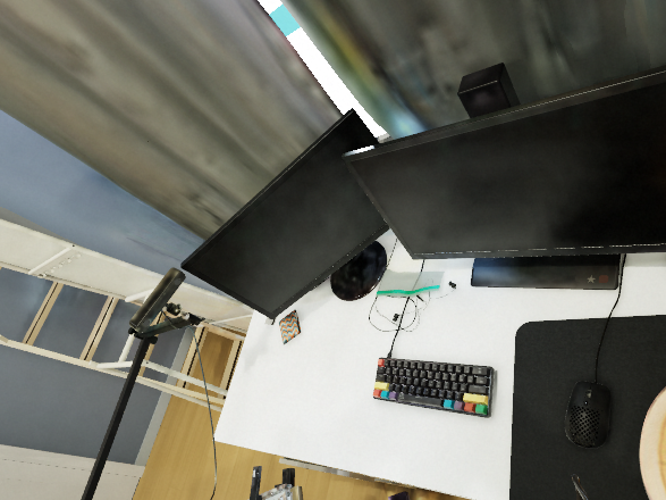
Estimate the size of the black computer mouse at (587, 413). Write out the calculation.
True size ≈ 11.6 cm
Edge pixels: (584, 447), (590, 381)
Size in the image = √((590 - 584)² + (447 - 381)²) = 66 px
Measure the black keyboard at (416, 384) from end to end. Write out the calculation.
True size ≈ 28.4 cm
Edge pixels: (375, 381), (492, 392)
Size in the image = √((492 - 375)² + (392 - 381)²) = 118 px
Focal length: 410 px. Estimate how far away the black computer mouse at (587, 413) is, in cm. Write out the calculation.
Distance from the camera = focal length × true size / size in the image = 410 × 11.6 / 66 = 72.1 cm
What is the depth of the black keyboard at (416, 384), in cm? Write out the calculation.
Distance from the camera = focal length × true size / size in the image = 410 × 28.4 / 118 = 98.7 cm
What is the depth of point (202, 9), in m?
0.770
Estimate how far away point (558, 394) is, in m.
0.782
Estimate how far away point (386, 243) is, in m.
1.257
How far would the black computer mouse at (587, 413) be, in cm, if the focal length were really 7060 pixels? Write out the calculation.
Distance from the camera = focal length × true size / size in the image = 7060 × 11.6 / 66 = 1240.8 cm
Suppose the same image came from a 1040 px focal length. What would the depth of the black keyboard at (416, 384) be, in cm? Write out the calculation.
Distance from the camera = focal length × true size / size in the image = 1040 × 28.4 / 118 = 250.3 cm
